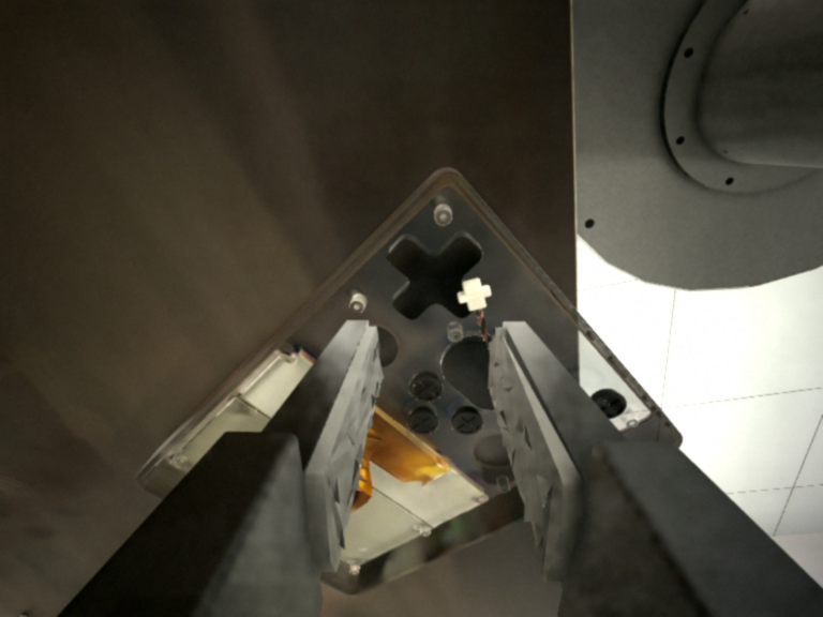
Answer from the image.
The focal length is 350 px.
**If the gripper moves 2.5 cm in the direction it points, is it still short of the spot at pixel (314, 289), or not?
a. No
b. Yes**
a

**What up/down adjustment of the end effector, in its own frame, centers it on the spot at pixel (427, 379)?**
1.0 cm down.

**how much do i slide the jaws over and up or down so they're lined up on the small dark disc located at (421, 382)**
0.3 cm left, then 1.1 cm down.

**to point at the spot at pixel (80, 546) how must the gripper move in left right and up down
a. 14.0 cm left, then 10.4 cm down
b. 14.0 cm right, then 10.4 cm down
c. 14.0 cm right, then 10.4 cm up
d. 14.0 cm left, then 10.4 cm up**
a

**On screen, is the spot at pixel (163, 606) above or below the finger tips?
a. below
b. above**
a

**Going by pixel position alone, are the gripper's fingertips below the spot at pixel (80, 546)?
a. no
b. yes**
a

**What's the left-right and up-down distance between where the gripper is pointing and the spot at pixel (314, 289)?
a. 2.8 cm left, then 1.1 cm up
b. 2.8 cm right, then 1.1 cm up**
a

